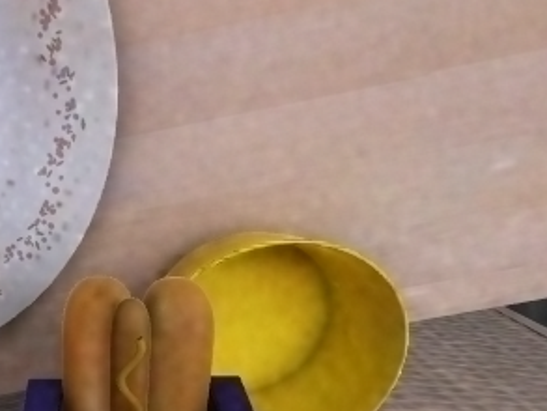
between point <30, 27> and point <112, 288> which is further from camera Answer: point <30, 27>
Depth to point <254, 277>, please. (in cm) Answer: 23
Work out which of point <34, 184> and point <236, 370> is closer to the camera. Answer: point <34, 184>
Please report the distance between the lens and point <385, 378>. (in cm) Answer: 22
